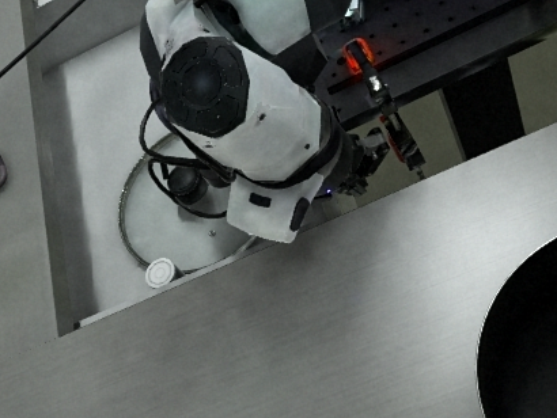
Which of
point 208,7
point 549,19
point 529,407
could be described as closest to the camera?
point 208,7

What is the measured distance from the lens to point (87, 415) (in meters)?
0.849

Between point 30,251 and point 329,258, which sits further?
point 30,251

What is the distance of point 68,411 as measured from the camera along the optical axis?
2.819 ft

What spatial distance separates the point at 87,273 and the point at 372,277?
522mm

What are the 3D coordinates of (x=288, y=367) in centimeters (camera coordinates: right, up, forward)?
(1.0, -15.0, 79.6)

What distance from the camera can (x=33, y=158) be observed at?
1.057 meters

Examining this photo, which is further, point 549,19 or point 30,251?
point 30,251

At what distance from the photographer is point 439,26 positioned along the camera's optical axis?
85.8 centimetres

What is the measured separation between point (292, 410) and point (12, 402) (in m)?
0.320

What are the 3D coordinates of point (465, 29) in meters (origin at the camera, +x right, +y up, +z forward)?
(0.186, 0.179, 0.856)

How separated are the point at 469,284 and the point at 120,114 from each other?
0.718 metres

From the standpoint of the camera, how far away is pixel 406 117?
200.7cm

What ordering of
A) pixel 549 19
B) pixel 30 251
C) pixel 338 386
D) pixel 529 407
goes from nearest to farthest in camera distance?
pixel 529 407
pixel 338 386
pixel 549 19
pixel 30 251

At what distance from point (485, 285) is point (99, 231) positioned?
0.634 m

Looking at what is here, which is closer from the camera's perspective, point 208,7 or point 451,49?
point 208,7

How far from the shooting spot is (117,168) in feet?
4.140

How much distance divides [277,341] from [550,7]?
1.370 feet

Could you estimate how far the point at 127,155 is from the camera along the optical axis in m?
1.268

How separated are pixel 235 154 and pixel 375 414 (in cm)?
27.6

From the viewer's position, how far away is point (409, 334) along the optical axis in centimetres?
77.0

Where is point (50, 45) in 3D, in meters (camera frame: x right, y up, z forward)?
(-0.374, 0.269, 1.384)

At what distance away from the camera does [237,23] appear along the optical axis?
64.5cm
